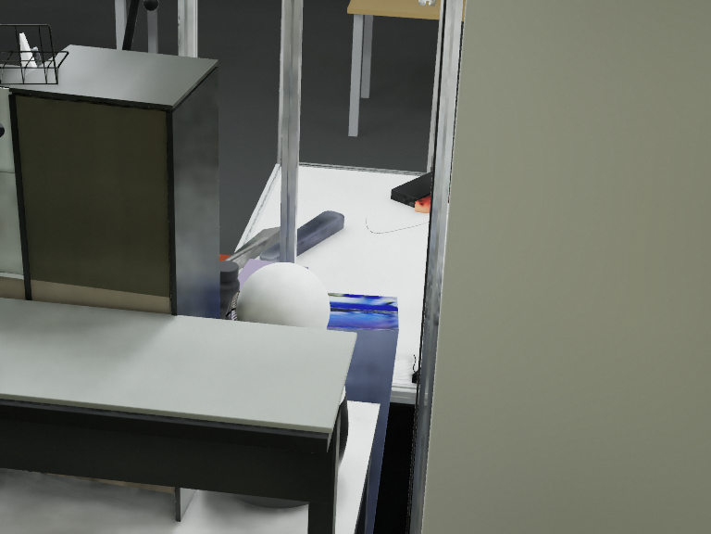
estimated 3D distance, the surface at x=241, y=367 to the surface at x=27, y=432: 0.40 meters
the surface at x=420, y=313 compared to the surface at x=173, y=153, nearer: the surface at x=173, y=153
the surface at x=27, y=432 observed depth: 2.32 meters
